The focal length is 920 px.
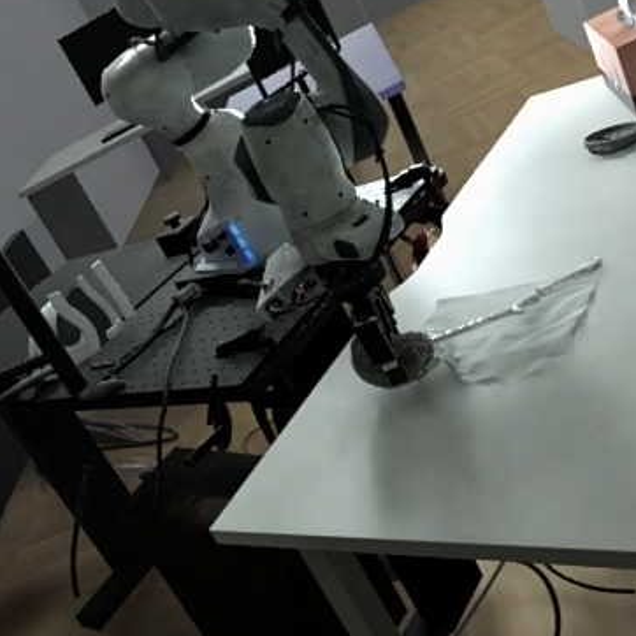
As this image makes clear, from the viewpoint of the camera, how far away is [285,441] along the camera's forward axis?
113.5 centimetres

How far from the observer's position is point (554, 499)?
83.8 centimetres

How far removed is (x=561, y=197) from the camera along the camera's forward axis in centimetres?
139.1

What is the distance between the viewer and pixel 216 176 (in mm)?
1459

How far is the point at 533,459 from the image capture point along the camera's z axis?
2.952 ft

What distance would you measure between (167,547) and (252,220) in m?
0.758

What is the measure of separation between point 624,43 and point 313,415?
0.778 m

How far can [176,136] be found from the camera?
1436 millimetres

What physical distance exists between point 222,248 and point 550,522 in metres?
0.865

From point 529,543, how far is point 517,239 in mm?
619

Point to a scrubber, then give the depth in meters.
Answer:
(413,352), 1.084 meters

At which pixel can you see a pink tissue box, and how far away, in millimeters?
(626, 46), 1461 millimeters

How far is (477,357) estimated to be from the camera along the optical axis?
1.099 m

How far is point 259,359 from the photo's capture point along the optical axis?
1288 millimetres

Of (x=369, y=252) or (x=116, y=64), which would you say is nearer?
(x=369, y=252)

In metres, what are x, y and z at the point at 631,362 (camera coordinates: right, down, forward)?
(0.315, 0.046, 0.965)

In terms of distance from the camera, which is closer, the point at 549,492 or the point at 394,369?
the point at 549,492

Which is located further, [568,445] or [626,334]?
[626,334]

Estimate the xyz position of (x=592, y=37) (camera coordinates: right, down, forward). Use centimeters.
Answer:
(46.5, -47.7, 163.5)
